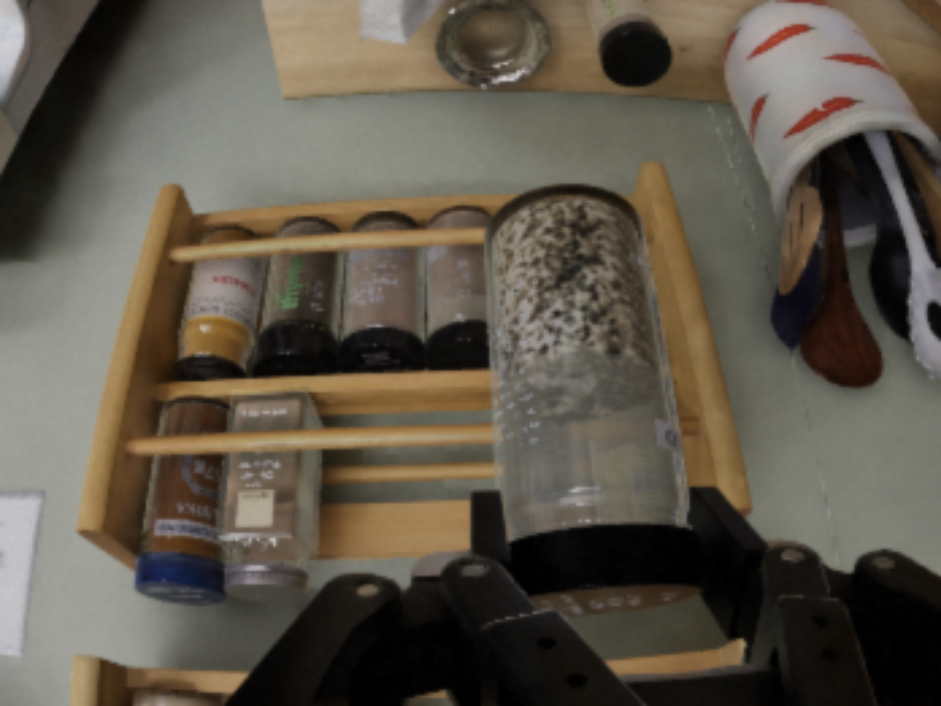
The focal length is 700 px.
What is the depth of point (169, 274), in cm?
38.9
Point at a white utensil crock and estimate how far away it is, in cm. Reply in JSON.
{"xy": [790, 52], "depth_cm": 43.3}
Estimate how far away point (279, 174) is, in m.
0.532
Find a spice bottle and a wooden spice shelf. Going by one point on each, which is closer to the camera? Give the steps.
Spice bottle: pixel (555, 409), depth ≈ 15.5 cm
Wooden spice shelf: pixel (158, 277), depth ≈ 37.3 cm
Depths: 15.5 < 37.3
Closer to the camera: spice bottle
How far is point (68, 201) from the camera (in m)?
0.528
